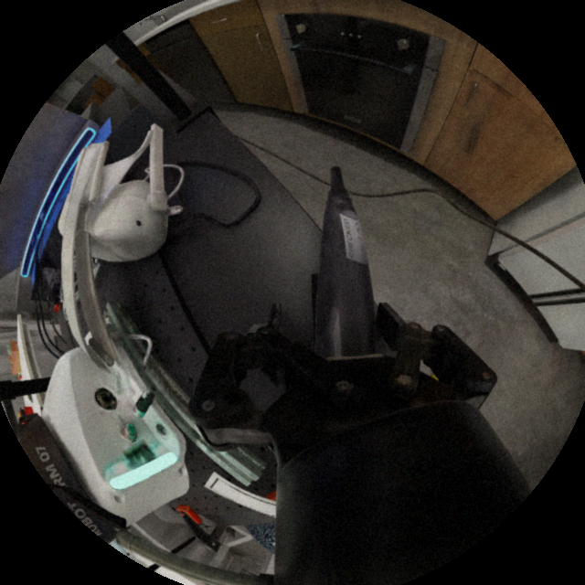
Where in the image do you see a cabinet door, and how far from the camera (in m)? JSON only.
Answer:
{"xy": [475, 159], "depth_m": 0.499}

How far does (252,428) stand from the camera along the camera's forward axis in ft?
0.215

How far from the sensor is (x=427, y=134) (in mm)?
578

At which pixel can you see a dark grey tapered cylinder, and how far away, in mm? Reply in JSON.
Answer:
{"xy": [340, 257], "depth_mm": 150}

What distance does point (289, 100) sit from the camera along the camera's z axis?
827mm

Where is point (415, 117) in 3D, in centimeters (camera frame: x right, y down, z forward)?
(46.1, -65.6, 52.0)

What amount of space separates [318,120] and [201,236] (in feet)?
4.102

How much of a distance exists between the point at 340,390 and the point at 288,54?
43.19 inches

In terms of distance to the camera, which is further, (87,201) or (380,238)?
(380,238)

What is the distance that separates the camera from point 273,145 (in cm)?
105.1

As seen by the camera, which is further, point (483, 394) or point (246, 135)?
point (246, 135)

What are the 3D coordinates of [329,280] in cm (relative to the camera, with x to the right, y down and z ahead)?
(2.6, -0.9, 15.1)

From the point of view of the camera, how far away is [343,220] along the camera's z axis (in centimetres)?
15.6

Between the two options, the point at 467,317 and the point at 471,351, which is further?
the point at 467,317

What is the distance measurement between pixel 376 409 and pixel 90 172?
0.323 m

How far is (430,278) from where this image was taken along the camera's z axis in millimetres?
836

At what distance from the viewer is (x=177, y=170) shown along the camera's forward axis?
0.242 metres

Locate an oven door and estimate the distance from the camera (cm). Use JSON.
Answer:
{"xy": [323, 80], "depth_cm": 58.1}

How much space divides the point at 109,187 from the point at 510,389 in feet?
5.375

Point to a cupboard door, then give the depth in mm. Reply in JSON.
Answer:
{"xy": [249, 58], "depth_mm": 588}

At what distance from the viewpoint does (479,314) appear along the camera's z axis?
0.764 meters
